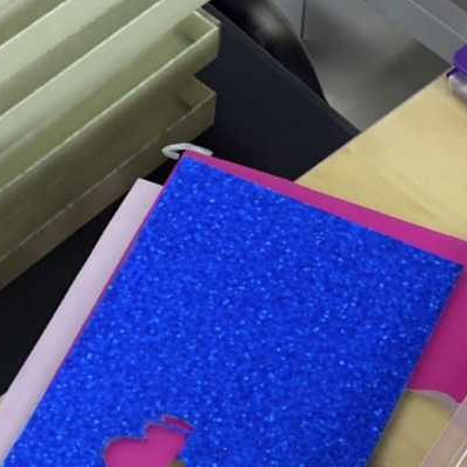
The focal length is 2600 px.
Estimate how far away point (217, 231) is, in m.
1.30
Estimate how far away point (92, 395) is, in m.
1.23
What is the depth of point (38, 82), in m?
1.53
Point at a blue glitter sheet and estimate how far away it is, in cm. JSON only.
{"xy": [241, 349], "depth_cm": 124.7}
